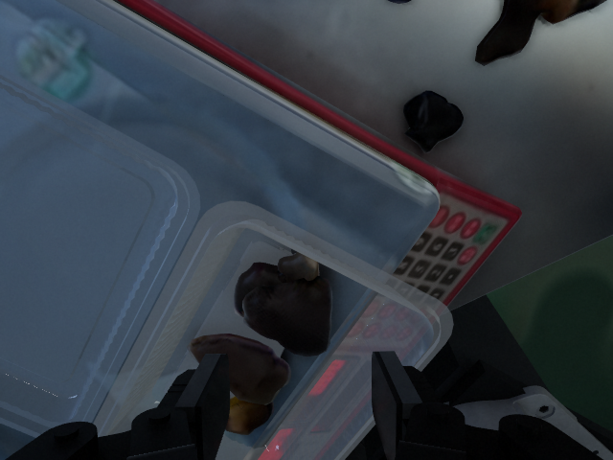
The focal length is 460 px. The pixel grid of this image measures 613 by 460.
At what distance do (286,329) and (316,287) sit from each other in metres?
0.025

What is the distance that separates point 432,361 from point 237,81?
344mm

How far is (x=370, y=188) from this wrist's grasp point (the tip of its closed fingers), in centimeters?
10.1

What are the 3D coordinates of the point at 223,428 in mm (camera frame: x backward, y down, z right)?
(-140, 61, -25)

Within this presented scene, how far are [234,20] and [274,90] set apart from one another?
0.102 meters

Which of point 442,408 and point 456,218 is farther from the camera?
point 456,218

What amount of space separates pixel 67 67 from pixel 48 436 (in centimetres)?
15.0

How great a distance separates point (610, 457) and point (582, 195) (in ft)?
0.872

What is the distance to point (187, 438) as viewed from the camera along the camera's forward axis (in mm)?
97

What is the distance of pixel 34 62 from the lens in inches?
7.44

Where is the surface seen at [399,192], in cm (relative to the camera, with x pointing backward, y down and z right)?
(-21.4, -1.8, 4.3)

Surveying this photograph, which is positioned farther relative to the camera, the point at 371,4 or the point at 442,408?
the point at 371,4

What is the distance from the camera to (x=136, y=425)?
103mm

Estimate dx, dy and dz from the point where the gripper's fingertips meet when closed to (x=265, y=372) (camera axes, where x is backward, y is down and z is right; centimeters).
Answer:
(-9.9, 2.6, -2.0)

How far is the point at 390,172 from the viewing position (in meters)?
0.211

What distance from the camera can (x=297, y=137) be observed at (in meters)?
0.203

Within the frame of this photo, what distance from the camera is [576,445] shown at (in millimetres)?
93

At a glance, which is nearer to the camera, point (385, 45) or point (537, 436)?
point (537, 436)

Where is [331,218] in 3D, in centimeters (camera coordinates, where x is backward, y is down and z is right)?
(-21.9, -0.6, 1.2)

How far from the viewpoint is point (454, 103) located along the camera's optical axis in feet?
1.009

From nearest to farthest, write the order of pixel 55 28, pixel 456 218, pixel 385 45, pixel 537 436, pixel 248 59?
pixel 537 436 → pixel 55 28 → pixel 248 59 → pixel 456 218 → pixel 385 45

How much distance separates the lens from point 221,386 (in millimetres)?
138

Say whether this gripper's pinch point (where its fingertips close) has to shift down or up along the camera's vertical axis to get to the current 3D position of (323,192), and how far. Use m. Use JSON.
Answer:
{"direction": "up", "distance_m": 0.067}

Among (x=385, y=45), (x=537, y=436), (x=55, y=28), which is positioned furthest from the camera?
(x=385, y=45)

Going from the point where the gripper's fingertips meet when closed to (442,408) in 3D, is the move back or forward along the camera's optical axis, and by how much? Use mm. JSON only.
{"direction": "back", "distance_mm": 41}

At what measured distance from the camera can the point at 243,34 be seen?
289 millimetres

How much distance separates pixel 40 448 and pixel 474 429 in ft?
0.312
